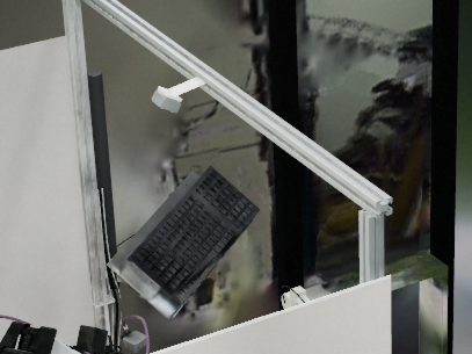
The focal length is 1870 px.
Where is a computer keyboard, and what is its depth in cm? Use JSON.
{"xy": [209, 222], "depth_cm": 428.0}
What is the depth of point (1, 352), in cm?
374.2
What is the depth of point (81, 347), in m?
4.03
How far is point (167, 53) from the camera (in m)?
3.49
